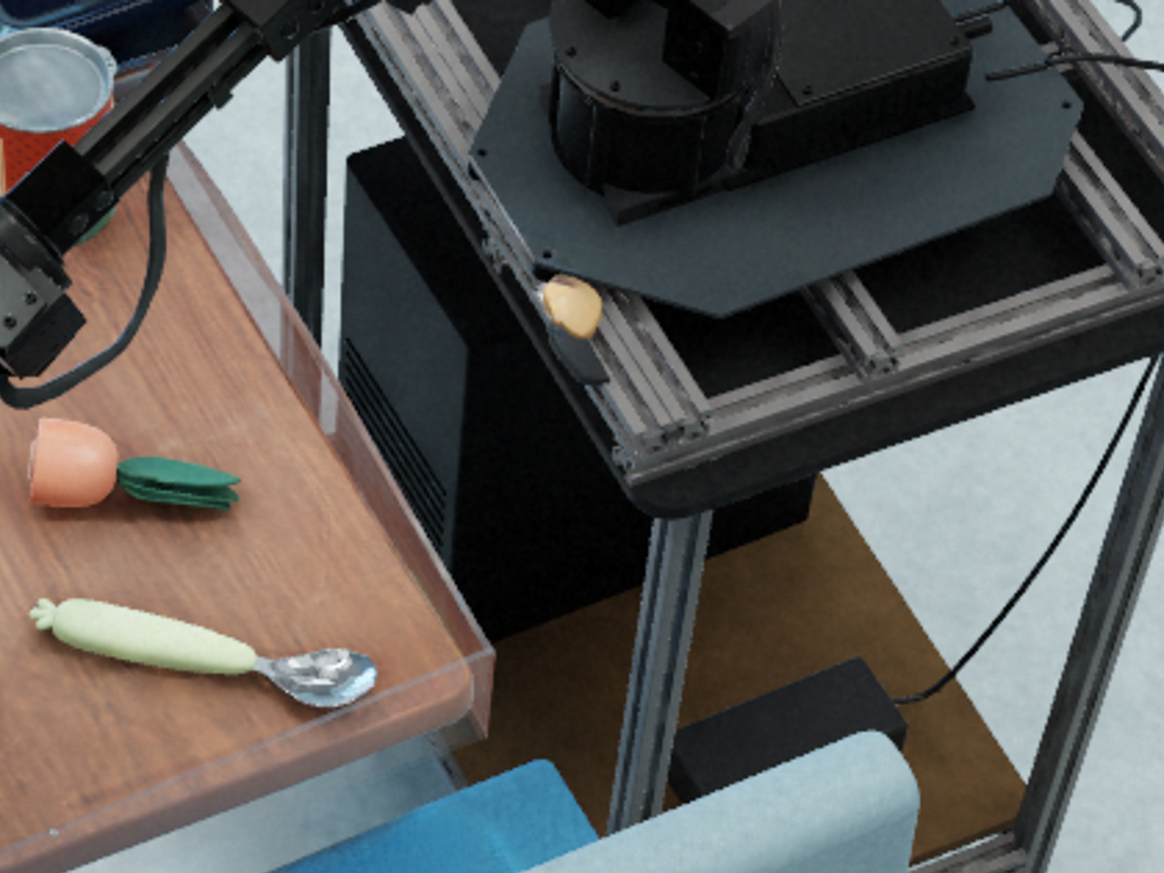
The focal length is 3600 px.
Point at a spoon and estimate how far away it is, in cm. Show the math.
Location: (112, 636)
Edge pixels: (36, 621), (373, 686)
Apparent span = √((373 - 36)² + (686 - 621)²) = 343 px
Actual span ≈ 14.9 cm
Depth = focal length × actual span / apparent span = 3600 × 14.9 / 343 = 156.4 cm
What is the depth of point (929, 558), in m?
2.497
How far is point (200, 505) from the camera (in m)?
1.597
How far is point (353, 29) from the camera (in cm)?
182.2
